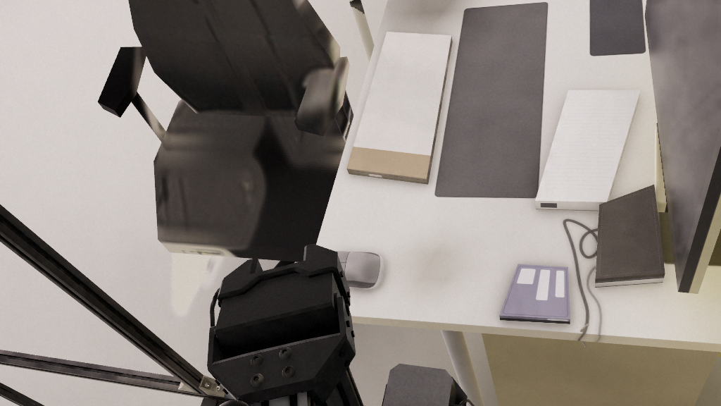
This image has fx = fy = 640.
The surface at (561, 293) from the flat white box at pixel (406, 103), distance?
roughly 475 mm

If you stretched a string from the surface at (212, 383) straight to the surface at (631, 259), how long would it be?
roughly 623 mm

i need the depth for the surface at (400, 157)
roughly 1119 mm

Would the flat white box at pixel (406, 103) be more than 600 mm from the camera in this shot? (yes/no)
yes

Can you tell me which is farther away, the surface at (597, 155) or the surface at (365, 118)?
the surface at (365, 118)

